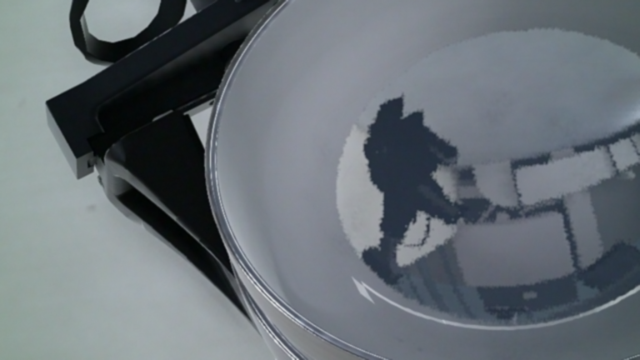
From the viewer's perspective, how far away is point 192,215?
0.432 metres

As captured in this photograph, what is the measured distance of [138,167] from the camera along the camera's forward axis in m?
0.428

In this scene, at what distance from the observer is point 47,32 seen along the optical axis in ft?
1.821

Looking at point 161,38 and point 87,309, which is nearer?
point 161,38

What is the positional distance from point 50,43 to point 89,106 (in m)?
0.113

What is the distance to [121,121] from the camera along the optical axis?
453 millimetres

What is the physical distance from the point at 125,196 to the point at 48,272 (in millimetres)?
45

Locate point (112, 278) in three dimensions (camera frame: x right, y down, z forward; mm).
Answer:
(-63, 30, 485)

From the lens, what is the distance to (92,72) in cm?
54.1

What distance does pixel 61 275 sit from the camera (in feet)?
1.602

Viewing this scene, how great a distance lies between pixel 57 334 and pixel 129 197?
48mm

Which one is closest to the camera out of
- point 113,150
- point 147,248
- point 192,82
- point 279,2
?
point 279,2

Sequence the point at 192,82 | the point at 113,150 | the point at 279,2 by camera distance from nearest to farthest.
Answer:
the point at 279,2 < the point at 113,150 < the point at 192,82

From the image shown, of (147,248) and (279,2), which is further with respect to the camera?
(147,248)

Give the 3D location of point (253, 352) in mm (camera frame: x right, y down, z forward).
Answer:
(-19, 50, 463)

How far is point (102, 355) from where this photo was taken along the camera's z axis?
46.8cm

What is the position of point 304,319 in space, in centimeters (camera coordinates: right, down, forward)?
(-0.3, 2.9, 33.3)

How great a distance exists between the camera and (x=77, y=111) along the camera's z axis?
17.51 inches

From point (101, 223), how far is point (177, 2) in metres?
0.074

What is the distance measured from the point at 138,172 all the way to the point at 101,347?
0.068 meters

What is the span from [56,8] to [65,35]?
0.014 meters

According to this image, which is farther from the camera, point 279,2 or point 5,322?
point 5,322

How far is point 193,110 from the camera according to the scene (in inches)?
18.04
